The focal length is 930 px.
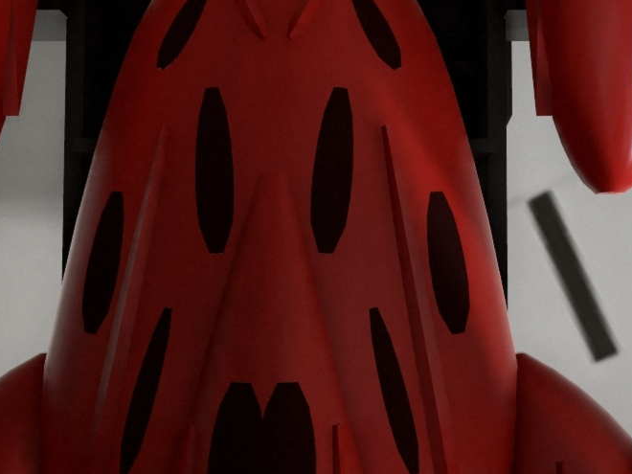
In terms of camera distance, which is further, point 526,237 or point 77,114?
point 526,237

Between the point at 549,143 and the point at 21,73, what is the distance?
9.3 cm

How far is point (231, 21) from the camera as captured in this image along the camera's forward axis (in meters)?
0.07

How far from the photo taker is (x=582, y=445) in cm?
7.2

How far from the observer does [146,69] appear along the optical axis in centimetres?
7.6

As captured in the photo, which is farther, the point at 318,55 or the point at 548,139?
the point at 548,139

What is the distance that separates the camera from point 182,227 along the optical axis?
70mm

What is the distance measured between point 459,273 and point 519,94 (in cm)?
8.2

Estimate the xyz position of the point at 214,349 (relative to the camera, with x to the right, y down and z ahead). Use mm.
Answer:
(-7, 8, 67)

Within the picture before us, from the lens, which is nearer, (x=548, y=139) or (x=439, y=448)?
(x=439, y=448)

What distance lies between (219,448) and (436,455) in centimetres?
1.6

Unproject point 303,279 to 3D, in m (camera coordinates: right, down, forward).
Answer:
(-0.001, 0.003, 0.067)

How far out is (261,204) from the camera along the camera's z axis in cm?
6.9

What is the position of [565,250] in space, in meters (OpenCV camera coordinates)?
(0.039, 0.002, 0.144)

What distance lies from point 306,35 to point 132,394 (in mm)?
30

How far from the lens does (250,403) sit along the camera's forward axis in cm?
6.3

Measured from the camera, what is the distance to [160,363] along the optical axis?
6.8 centimetres

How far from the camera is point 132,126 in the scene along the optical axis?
7.5 centimetres

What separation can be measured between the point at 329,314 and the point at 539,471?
0.02 meters

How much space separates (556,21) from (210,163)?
0.03 m

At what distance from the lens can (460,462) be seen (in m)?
0.07
